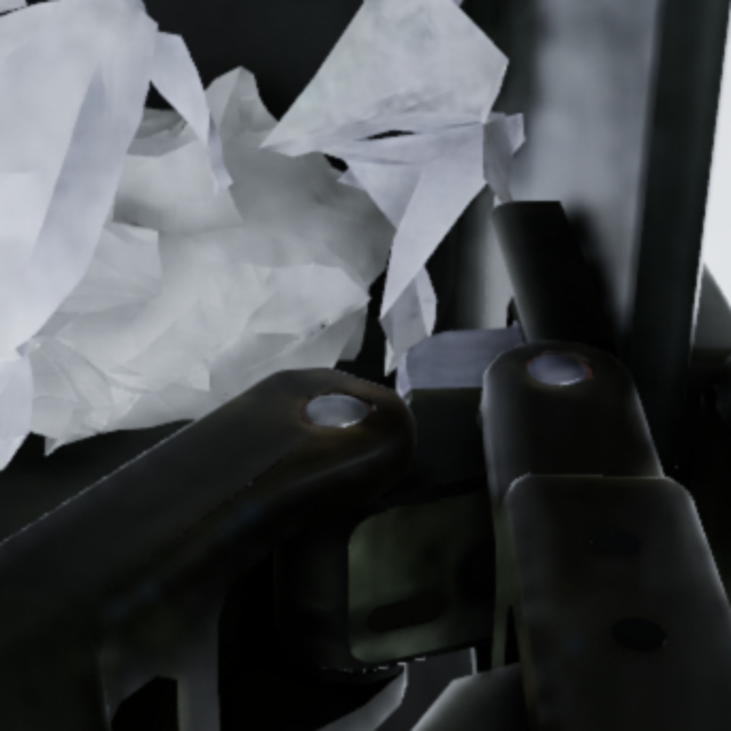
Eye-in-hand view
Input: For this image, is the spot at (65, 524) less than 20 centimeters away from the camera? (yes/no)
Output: yes
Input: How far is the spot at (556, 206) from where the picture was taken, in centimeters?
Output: 16.4 centimeters
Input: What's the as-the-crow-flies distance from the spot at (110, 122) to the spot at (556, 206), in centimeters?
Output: 6.3 centimeters
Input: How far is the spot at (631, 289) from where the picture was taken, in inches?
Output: 5.2 inches
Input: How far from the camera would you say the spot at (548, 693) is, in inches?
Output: 3.4 inches
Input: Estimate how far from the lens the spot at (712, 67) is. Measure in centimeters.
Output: 12.1 centimeters
